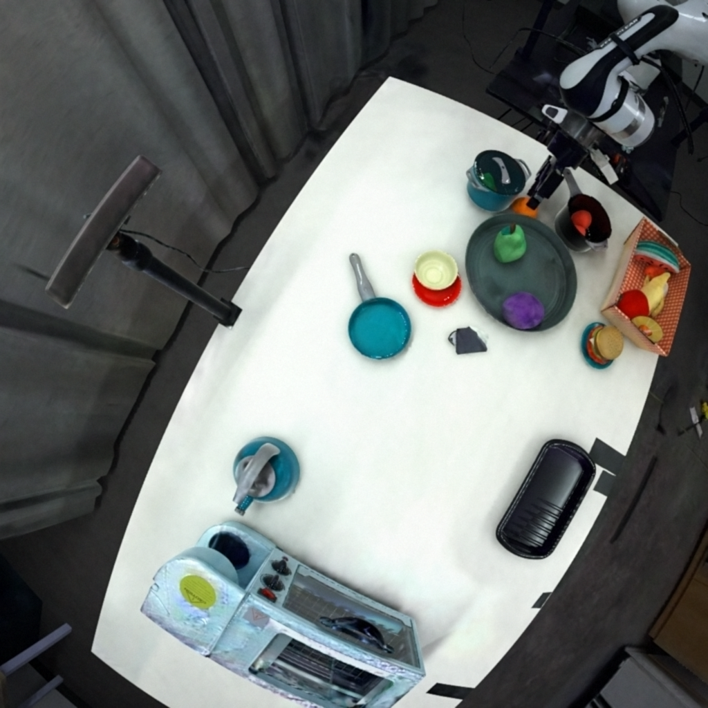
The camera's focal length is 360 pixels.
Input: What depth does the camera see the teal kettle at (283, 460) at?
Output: 591 millimeters
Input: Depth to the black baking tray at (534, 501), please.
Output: 612 millimeters
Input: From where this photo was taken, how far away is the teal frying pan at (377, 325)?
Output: 660 millimeters
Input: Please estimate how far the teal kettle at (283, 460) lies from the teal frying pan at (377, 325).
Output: 297 millimeters
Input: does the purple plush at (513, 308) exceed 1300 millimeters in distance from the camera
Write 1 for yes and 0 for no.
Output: 0
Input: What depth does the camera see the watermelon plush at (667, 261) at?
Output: 563 millimeters
